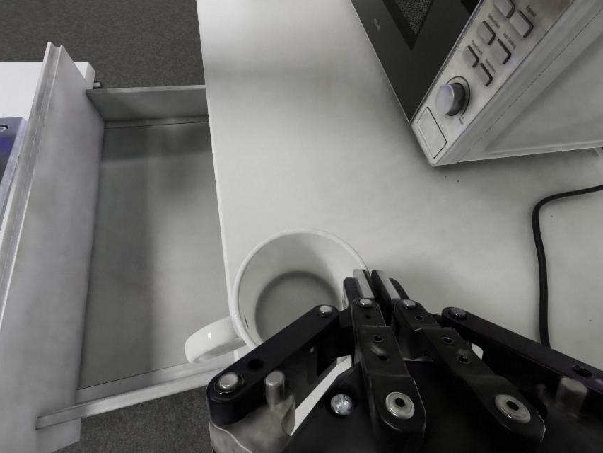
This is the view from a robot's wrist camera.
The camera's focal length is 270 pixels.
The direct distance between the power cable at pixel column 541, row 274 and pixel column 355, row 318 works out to 31.7 cm.
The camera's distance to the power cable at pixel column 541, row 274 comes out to 29.7 cm.
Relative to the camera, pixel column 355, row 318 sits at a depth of 10.7 cm.
